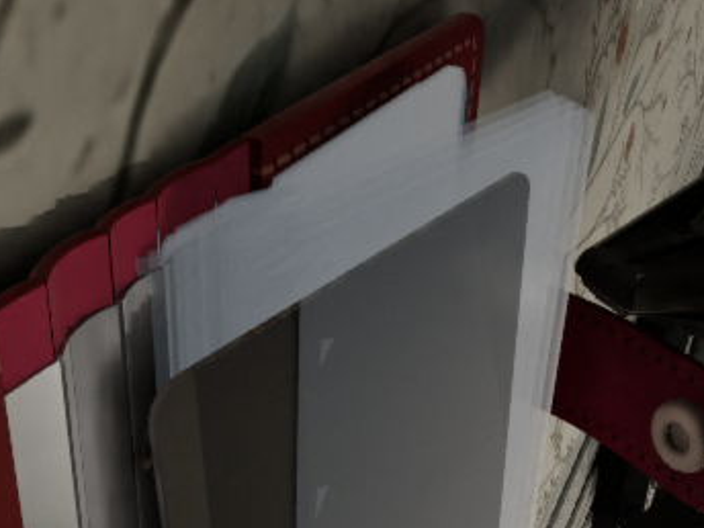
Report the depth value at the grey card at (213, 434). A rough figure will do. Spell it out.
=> nine centimetres
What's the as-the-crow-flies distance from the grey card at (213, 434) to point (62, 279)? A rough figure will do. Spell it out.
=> two centimetres
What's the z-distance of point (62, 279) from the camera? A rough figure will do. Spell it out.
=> eight centimetres
